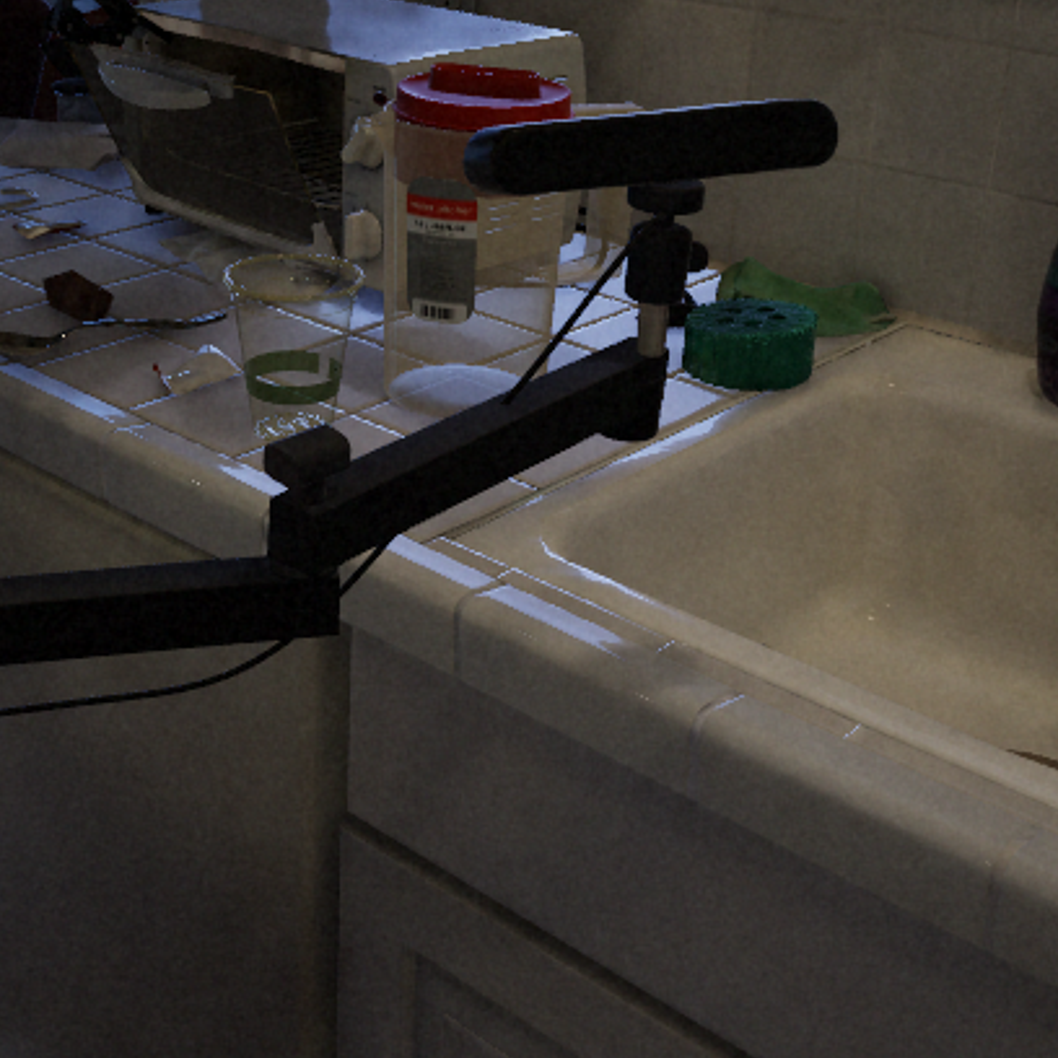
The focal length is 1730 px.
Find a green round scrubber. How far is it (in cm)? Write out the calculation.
Position in the image: (722, 348)
Edges: (684, 344), (813, 344)
Size in pixels = 813 − 684 = 129 px
Physical size ≈ 9.2 cm
Distance from the camera = focal length × physical size / size in pixels = 1730 × 9.2 / 129 = 123.4 cm
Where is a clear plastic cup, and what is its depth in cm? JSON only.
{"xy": [302, 390], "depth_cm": 112.8}
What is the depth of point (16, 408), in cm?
122.0
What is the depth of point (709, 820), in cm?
88.9
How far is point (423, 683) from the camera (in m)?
1.02
